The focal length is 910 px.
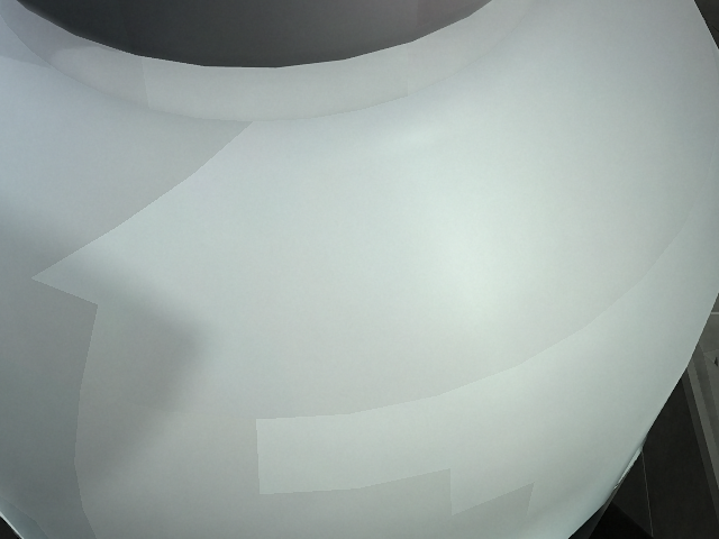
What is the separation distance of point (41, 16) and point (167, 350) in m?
0.013

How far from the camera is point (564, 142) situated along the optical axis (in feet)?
0.123

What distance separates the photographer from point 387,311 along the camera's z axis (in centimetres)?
3.4

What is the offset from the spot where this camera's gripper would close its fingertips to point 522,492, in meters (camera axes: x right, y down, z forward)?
(0.012, -0.017, -0.079)

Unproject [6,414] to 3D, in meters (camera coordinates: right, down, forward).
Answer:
(-0.014, 0.006, 0.036)

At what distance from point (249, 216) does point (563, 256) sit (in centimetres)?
1.3

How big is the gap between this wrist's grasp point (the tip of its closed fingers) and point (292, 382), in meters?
0.087

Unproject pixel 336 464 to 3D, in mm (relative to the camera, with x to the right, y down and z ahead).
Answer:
(-1, 8, 35)

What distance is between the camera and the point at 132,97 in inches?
1.37

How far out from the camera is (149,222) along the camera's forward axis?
0.113 ft

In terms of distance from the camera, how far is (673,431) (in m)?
0.413

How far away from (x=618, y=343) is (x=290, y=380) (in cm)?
1.4

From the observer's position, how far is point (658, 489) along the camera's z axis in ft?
1.419

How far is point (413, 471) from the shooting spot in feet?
0.117

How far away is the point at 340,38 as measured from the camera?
3.2cm

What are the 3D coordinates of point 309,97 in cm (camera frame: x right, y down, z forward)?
(-0.2, -0.6, 3.4)

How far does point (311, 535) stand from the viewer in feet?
0.121
